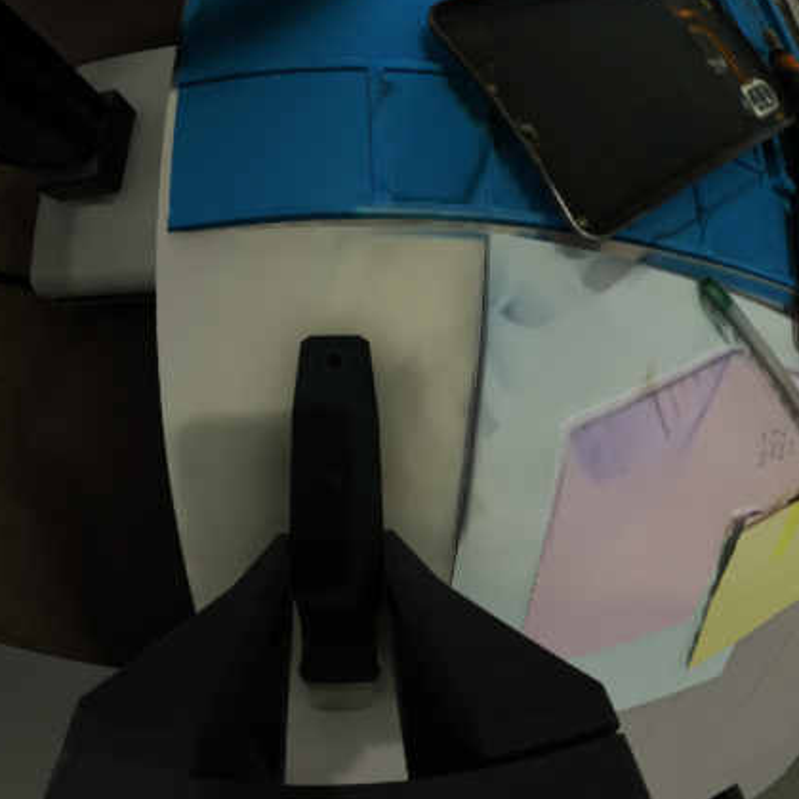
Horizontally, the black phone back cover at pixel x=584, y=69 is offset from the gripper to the right.
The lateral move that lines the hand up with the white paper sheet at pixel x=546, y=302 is 2.3 inches right.
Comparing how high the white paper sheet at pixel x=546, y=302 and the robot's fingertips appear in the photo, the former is higher.
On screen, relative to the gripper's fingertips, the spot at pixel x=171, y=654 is lower.
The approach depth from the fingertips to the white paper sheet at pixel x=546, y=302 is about 0.8 inches.
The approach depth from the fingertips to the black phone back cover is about 1.4 inches.
